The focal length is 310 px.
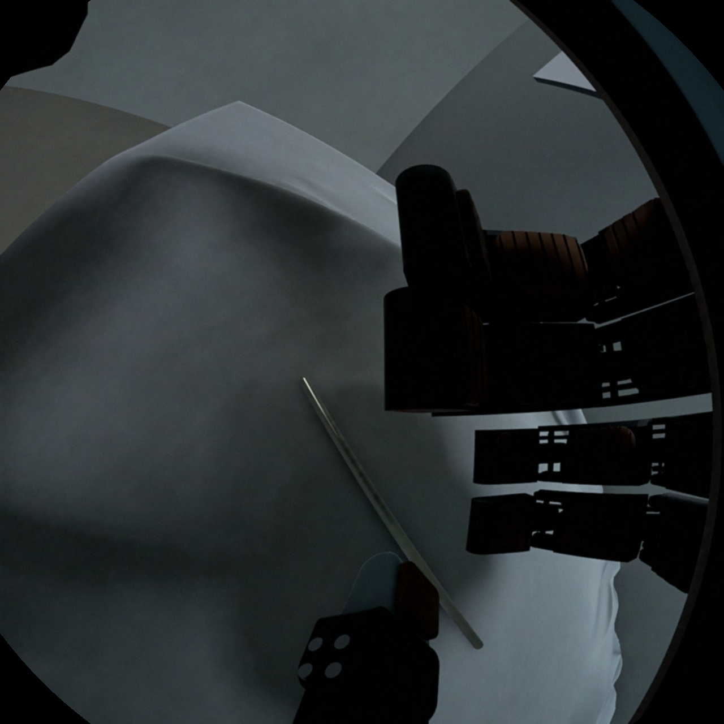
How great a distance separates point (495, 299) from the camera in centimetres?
6.6

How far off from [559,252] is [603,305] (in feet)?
0.07

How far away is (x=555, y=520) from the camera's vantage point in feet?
0.28

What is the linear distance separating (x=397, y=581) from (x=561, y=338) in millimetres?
70

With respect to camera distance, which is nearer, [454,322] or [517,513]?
[454,322]

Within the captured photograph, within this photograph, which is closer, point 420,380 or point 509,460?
point 420,380

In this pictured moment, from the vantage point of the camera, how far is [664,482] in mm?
55

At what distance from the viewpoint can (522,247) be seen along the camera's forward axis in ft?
0.21

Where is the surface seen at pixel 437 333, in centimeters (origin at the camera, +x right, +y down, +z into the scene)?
(1.2, -0.4, 4.7)

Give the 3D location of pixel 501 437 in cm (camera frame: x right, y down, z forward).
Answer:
(4.7, 2.6, 9.6)

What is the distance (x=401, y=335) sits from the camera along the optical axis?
48mm

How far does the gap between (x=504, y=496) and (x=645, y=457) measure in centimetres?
5.3

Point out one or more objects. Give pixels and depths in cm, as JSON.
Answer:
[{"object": "metal chopstick", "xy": [314, 396], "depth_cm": 14.1}]

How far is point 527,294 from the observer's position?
63 mm

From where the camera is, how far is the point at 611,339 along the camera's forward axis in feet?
0.22

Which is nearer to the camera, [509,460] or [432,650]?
[432,650]

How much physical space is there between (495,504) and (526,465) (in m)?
0.02

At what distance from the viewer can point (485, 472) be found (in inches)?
3.84
